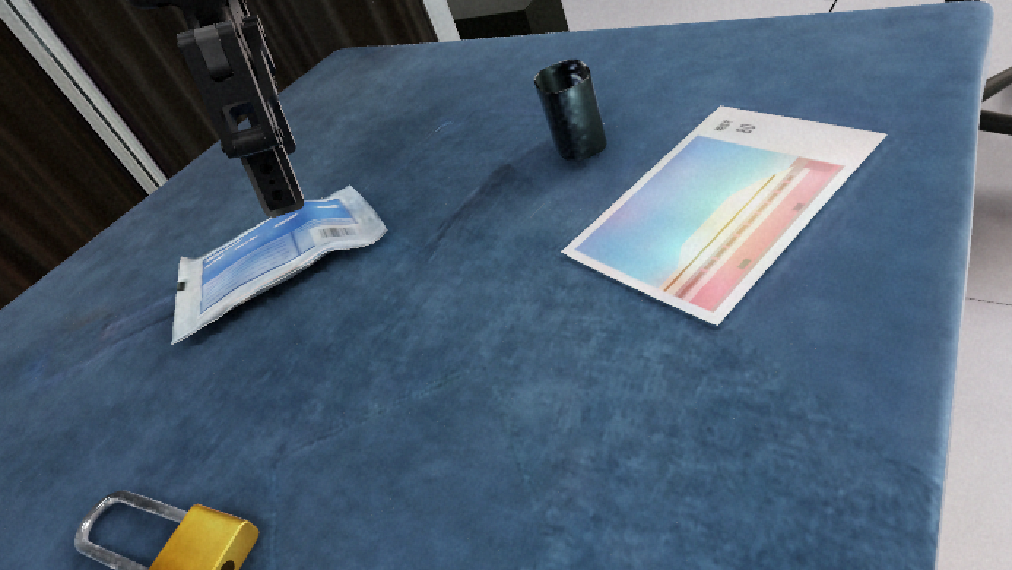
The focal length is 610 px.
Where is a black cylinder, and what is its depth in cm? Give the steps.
Pixel: (567, 84)
Endpoints: (557, 63), (588, 157)
Apparent size = sqrt((588 - 557)^2 + (157 - 63)^2) = 99 px
True size: about 6.1 cm
Depth = focal length * true size / apparent size = 610 * 6.1 / 99 = 37.6 cm
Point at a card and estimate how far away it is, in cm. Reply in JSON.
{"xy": [757, 171], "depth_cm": 31.3}
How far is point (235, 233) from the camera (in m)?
0.452
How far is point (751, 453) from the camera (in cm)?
21.0
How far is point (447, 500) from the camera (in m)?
0.234
